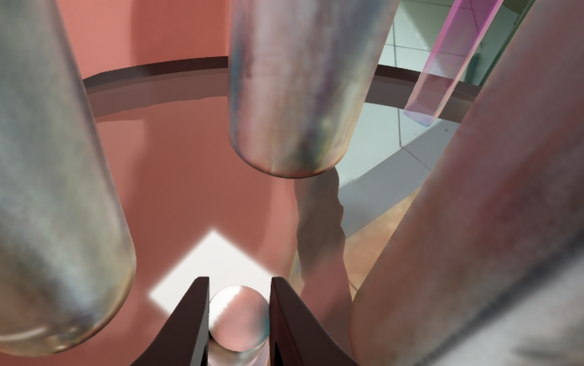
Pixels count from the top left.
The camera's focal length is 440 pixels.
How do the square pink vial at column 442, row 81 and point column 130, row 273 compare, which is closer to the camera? Point column 130, row 273.
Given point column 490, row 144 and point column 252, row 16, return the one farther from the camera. Point column 252, row 16.
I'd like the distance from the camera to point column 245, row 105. 195 mm.
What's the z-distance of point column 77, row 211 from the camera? 117 mm.
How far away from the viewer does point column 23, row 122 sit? 86 mm.
